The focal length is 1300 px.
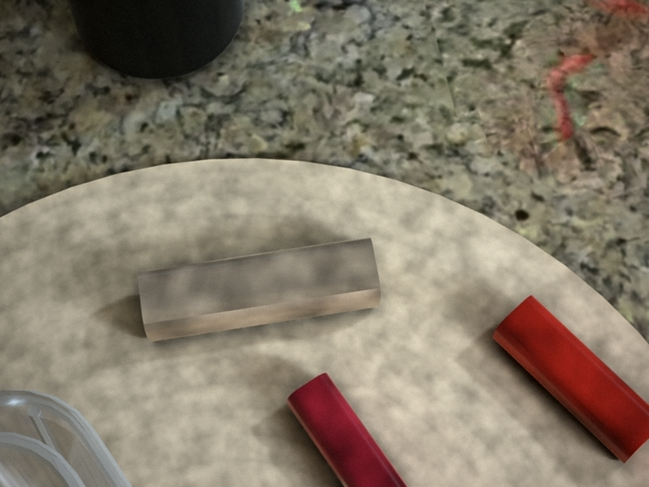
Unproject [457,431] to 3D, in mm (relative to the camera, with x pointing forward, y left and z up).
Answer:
(482, -49, -70)

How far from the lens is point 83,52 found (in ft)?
1.810

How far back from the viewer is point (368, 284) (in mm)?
482

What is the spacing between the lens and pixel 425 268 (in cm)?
50.8

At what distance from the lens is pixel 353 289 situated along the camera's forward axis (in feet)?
1.582

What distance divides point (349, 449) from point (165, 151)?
150mm

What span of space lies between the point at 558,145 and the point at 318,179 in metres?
0.100

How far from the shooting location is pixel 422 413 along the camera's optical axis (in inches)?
19.12

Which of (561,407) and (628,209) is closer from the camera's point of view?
(561,407)

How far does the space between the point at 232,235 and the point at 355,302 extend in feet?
0.199

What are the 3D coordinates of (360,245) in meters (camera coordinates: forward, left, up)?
(0.488, -0.013, -0.001)

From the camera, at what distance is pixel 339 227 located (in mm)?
516

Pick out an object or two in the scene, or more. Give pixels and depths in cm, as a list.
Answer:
- short red bar (554, 343): 47.7 cm
- long crimson bar (307, 401): 47.0 cm

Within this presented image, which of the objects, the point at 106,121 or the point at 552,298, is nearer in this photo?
the point at 552,298

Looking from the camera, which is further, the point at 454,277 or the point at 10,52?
the point at 10,52

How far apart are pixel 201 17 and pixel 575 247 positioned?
17.3 centimetres

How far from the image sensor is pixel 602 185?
0.527 metres

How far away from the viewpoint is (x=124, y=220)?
0.516 m
